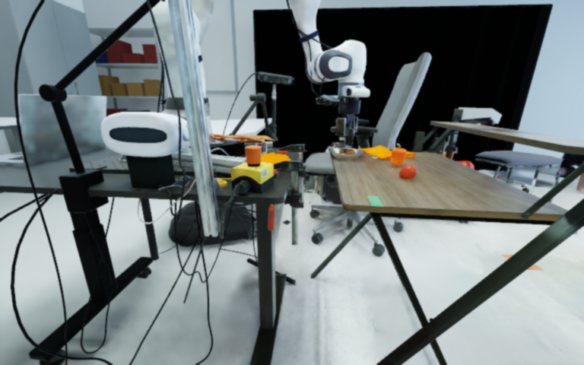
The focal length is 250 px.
Q: Give me the depth of the orange bell pepper at column 399, row 161. Give it in cm.
A: 83.8 cm.
Q: dist the silver frying pan at column 343, row 156 to the large orange towel at column 256, row 138? Give it in cm.
A: 32.9 cm.
Q: Where along the depth axis is the office chair at column 412, row 84, counting from the camera? Give it in cm.
A: 133.3 cm.
